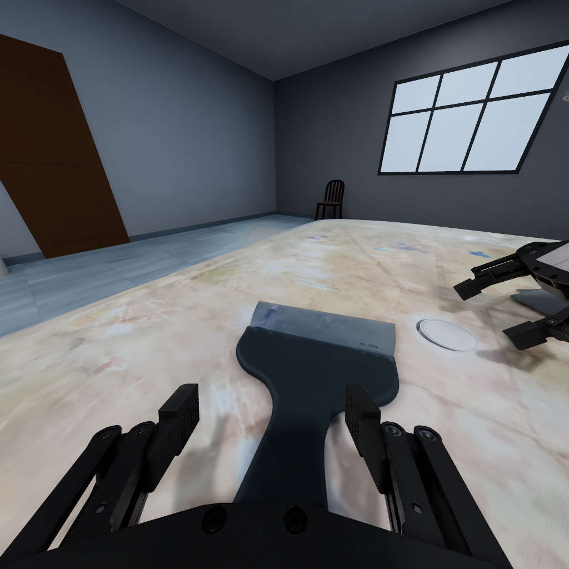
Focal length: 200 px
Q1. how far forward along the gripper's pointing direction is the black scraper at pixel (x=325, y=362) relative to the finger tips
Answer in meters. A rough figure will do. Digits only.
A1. 0.08

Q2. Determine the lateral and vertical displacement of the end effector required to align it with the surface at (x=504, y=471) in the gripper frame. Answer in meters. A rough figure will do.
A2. right 0.13, down 0.05

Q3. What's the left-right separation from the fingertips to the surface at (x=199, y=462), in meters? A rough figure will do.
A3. left 0.04

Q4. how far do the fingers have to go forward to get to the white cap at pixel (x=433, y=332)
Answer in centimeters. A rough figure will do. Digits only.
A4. 13

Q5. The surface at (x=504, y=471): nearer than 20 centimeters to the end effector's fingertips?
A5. Yep

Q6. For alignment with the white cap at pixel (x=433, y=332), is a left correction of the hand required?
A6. Nope

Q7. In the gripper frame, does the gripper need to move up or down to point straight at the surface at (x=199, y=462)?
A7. down

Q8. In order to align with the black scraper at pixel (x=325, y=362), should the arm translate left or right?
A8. right

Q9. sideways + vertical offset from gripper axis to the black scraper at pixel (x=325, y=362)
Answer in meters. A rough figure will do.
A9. right 0.04, down 0.02

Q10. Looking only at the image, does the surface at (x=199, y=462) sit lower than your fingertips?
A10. Yep

